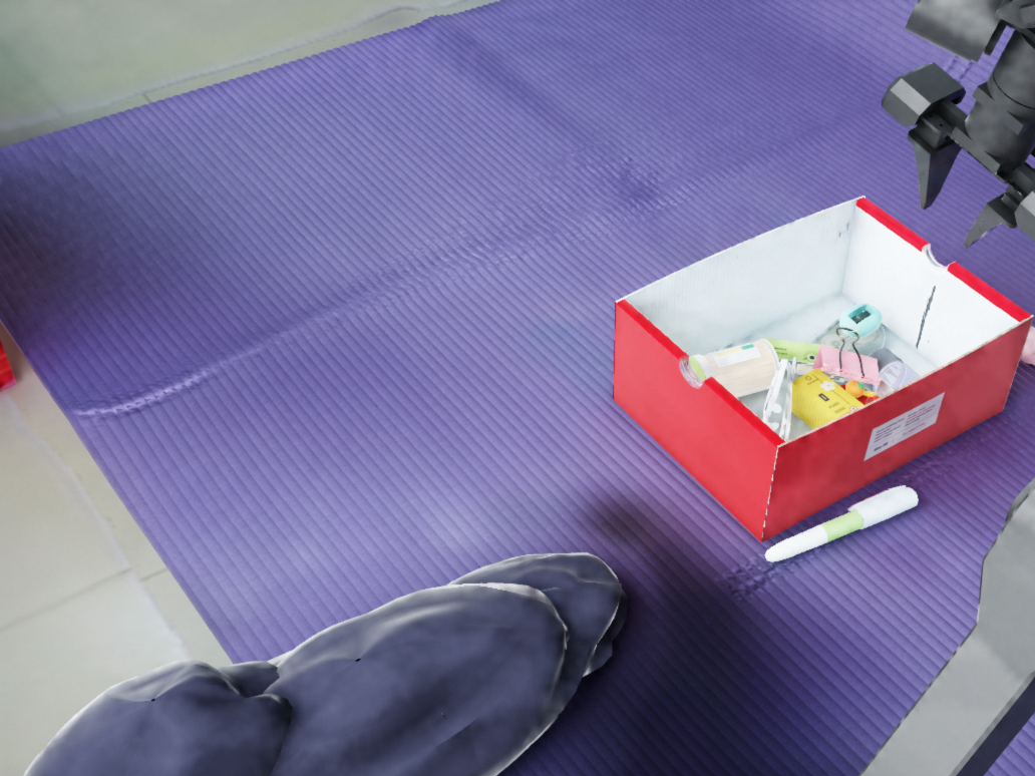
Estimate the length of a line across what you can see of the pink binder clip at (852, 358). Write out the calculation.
Real span ≈ 5.1 cm
Endpoints: (819, 347), (877, 366)
Span in the image = sqrt((877 - 819)^2 + (366 - 347)^2) = 61 px
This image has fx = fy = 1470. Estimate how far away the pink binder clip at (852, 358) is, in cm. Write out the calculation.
Distance = focal length * real span / span in the image = 1470 * 5.1 / 61 = 122.9 cm
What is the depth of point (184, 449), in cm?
118.2
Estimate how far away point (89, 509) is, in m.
1.146
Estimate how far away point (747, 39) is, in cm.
171.4
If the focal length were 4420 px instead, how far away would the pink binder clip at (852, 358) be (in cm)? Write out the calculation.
Distance = focal length * real span / span in the image = 4420 * 5.1 / 61 = 369.5 cm
